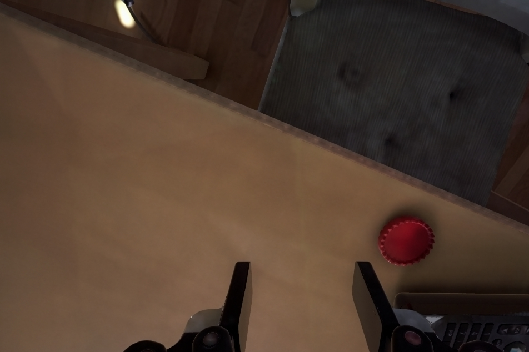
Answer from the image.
**Aligning with the spot at pixel 51,179. Lateral correction? Vertical correction?**
0.139 m to the left; 0.038 m up

**Work out how the tool tip must move in its own frame to touch the spot at pixel 454,1.**
0.195 m to the right; 0.179 m up; 0.267 m forward

**What is the fingertip distance to the red token?**
around 0.070 m

**The spot at pixel 327,146: left or right of the hand?**
right

